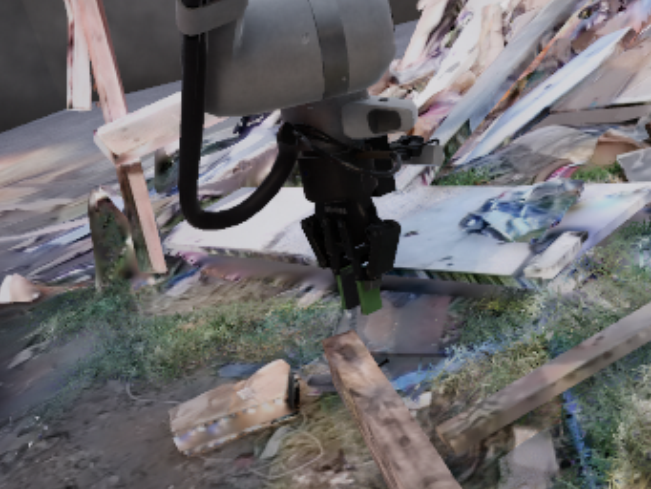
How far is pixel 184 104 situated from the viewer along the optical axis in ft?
2.005

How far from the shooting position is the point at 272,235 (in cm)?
121.5

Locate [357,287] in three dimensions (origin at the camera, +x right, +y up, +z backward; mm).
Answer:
(33, -45, -811)

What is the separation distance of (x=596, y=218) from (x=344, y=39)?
0.407 metres

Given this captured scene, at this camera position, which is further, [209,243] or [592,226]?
[209,243]

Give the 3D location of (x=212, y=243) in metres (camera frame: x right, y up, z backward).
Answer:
(-0.186, 0.002, -1.278)

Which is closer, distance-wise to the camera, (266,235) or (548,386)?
(548,386)

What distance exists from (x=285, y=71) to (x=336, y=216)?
8.14 inches

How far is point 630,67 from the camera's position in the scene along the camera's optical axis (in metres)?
1.242

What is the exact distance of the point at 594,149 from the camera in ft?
3.694

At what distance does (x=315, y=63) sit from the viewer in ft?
2.087

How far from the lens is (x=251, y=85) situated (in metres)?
0.631

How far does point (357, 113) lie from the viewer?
2.430 ft

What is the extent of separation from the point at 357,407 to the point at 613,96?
747 millimetres

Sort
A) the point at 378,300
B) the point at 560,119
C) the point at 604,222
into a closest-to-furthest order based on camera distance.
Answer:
the point at 378,300
the point at 604,222
the point at 560,119

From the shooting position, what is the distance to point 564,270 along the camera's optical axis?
0.826 metres

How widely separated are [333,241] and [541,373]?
24.2 centimetres
